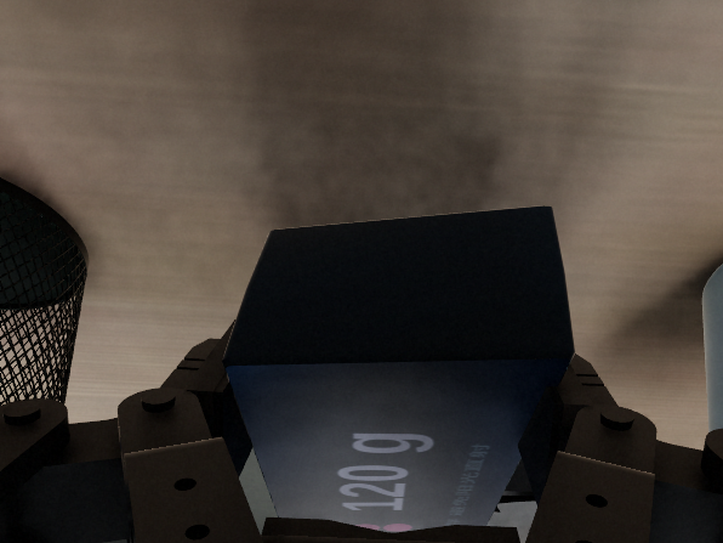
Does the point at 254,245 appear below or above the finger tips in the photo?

above

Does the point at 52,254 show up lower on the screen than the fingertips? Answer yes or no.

no

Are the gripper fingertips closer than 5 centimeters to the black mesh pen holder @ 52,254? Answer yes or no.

no

